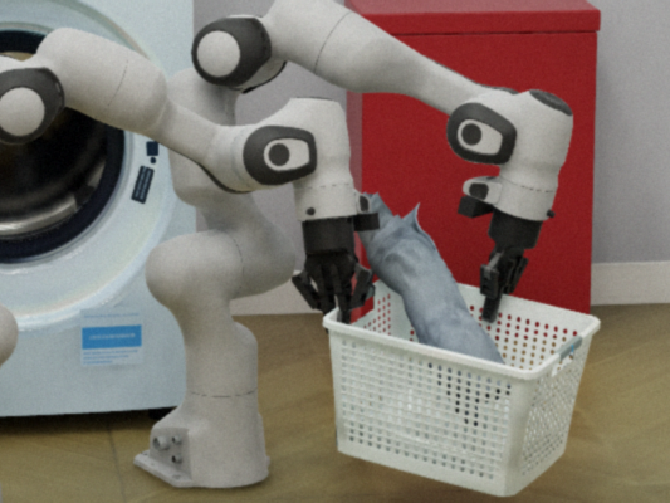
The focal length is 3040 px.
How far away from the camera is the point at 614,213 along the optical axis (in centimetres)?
570.7

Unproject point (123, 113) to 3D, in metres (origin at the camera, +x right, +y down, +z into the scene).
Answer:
(-0.296, -0.193, 4.264)

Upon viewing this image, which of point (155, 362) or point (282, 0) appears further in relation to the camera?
point (155, 362)

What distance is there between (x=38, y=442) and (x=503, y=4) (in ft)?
3.96

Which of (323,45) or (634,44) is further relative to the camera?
(634,44)

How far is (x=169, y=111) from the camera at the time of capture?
4.39 metres

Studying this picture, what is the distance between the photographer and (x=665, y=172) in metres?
5.70

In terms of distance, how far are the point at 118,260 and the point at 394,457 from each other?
2.294 ft

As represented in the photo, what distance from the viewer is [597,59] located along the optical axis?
5633 millimetres

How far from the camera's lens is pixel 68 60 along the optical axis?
4.22 meters

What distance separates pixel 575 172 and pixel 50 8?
1.12 metres

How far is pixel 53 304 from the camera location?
4.88 m

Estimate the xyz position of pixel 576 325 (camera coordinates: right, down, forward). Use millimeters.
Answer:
(355, 108, 4463)

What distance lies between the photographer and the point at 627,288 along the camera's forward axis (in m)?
5.73

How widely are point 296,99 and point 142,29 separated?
18.65 inches

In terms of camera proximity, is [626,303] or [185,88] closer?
[185,88]

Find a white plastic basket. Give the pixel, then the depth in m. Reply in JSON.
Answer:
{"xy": [373, 375], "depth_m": 4.560}

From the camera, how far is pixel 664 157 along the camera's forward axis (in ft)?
18.68
